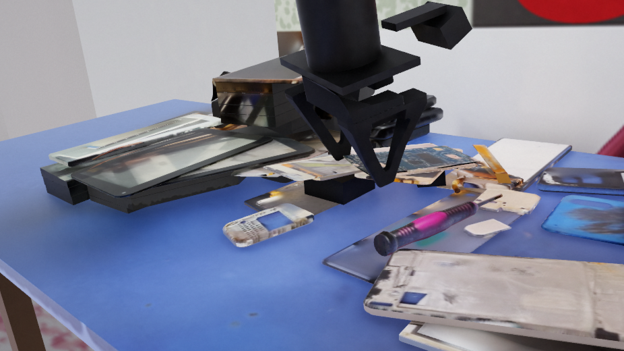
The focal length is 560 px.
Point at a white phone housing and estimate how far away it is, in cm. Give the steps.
Location: (253, 223)
Edge pixels: (228, 238), (305, 210)
Size in pixels = √((305 − 228)² + (238 − 210)²) = 82 px
Actual size ≈ 7.1 cm
Distance from the camera = focal length × actual size / size in pixels = 560 × 7.1 / 82 = 48.5 cm
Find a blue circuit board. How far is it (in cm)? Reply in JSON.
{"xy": [449, 160], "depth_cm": 50.1}
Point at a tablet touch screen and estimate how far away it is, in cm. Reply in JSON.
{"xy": [134, 177], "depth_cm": 51.7}
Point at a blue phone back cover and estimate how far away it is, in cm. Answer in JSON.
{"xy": [603, 225], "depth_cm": 41.1}
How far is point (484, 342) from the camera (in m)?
0.29
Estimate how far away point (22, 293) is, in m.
0.89
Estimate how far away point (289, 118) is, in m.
0.62
